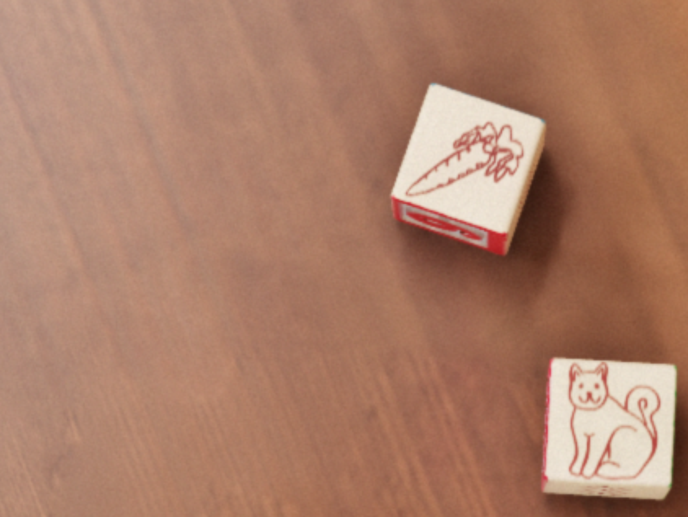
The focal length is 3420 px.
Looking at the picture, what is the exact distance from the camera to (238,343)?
850 mm

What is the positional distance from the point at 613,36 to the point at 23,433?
0.582ft

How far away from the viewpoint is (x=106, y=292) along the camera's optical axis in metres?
0.853

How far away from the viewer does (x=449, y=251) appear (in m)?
0.852

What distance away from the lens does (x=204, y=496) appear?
0.844 m

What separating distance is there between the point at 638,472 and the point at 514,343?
0.179 ft

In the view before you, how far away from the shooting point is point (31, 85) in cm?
86.2

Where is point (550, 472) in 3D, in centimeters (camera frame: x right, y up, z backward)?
(4.9, -5.1, -81.1)

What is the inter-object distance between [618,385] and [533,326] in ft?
0.133

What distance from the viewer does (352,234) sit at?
85.3 centimetres

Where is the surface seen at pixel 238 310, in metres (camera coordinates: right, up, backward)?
(-0.026, -0.013, -0.851)

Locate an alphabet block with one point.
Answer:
[587, 416]

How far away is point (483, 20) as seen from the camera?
86.1 centimetres

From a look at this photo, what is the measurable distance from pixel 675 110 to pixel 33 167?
16.1 centimetres

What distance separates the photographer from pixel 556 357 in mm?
846
